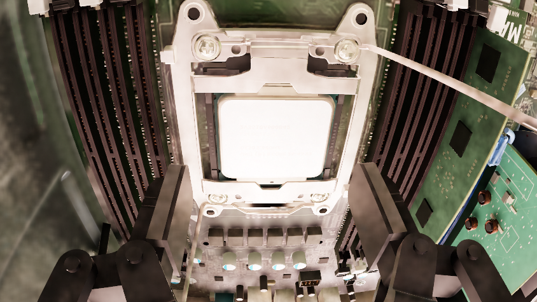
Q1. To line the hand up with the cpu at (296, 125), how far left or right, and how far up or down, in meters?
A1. right by 0.008 / up by 0.023

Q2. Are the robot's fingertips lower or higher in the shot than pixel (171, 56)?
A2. lower

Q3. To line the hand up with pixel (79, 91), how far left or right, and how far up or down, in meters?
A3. left by 0.074 / up by 0.038

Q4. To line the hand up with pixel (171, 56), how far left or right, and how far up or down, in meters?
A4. left by 0.035 / up by 0.050

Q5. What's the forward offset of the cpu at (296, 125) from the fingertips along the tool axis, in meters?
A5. 0.005

